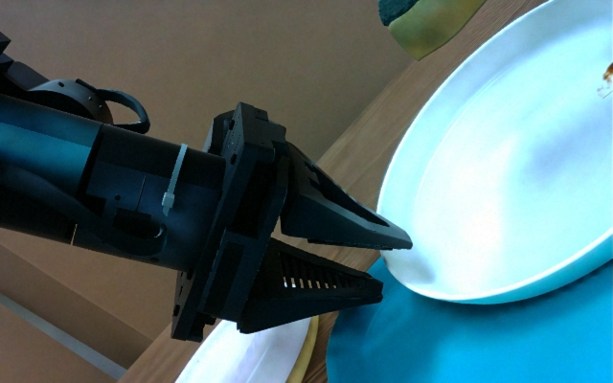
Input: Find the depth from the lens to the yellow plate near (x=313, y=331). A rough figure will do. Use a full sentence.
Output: Relative to the camera, the yellow plate near (x=313, y=331) sits at a depth of 41 cm.
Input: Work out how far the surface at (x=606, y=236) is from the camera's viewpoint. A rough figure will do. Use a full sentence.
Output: Along the camera's viewing axis, the surface at (x=606, y=236) is 22 cm out.
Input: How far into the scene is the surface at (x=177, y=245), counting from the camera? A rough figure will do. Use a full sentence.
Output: The z-distance from the camera to the surface at (x=177, y=245) is 26 cm.
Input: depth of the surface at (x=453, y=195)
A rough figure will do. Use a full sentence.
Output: The surface at (x=453, y=195) appears at a camera distance of 34 cm.
